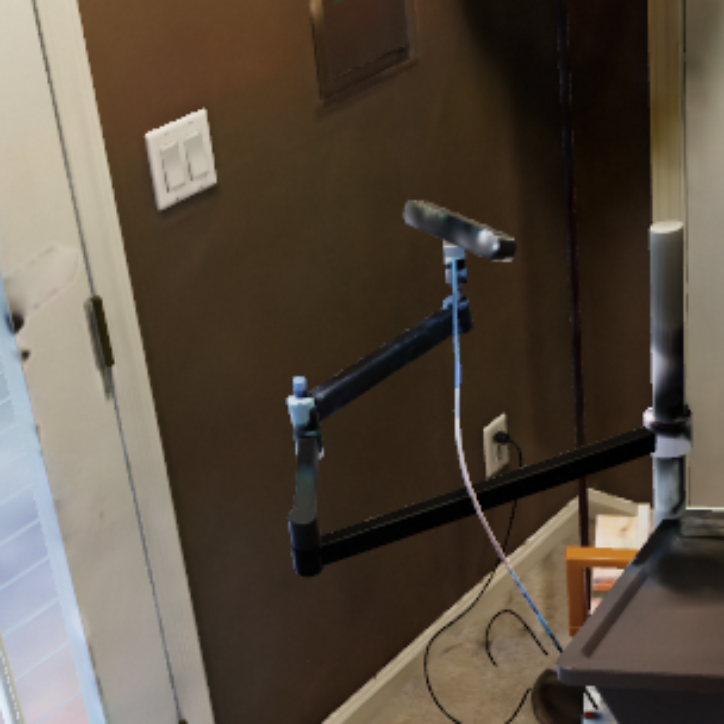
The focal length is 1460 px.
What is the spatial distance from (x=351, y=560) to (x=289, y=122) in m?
0.813

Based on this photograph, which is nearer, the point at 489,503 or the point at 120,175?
the point at 489,503

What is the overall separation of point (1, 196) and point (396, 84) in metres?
0.786

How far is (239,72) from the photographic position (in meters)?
2.072

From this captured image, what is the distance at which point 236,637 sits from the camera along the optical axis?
2377mm

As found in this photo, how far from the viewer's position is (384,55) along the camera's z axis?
90.69 inches

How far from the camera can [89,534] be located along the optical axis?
2.069 metres

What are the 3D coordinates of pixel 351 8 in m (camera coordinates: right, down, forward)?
(-0.017, -0.542, 2.219)

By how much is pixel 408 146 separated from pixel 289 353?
0.409 metres

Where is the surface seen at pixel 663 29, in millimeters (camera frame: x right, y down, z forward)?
(527, -582, 2560)

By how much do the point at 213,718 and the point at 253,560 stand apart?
0.852 feet

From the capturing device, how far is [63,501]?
2.014 meters

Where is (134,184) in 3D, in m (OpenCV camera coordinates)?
(-0.310, -0.241, 1.969)

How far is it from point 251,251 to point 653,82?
880mm

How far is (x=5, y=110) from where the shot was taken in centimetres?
177.8

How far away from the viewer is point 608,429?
3.071m

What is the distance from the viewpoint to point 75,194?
6.200 feet

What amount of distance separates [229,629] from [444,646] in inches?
24.94

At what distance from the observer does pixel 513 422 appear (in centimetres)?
288.4
